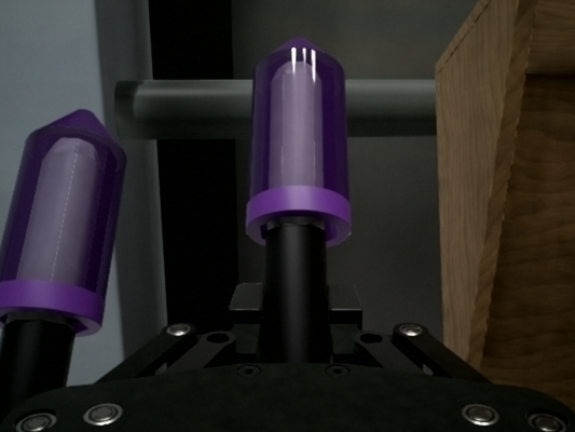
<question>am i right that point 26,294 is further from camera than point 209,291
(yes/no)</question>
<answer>No</answer>
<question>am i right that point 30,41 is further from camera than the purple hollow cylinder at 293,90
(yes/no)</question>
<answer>Yes</answer>
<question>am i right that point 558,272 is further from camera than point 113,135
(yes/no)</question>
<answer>No</answer>
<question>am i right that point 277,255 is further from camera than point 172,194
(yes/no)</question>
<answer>No</answer>
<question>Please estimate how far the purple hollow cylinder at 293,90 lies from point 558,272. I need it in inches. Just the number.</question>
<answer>4.7</answer>
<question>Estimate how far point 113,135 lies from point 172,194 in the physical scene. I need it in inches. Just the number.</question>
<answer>9.8</answer>
